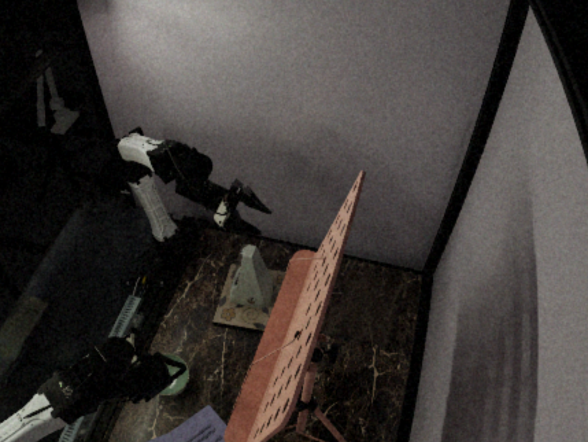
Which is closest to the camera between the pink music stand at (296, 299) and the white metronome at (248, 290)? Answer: Closer: the pink music stand
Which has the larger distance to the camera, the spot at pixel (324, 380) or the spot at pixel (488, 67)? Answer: Probably the spot at pixel (324, 380).
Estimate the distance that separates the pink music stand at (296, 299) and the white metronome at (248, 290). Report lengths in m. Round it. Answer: Straight line: 0.5 meters.
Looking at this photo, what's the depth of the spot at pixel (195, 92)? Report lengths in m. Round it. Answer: 1.2 meters, roughly.
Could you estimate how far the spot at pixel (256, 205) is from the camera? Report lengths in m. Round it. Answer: It's about 1.0 meters away.
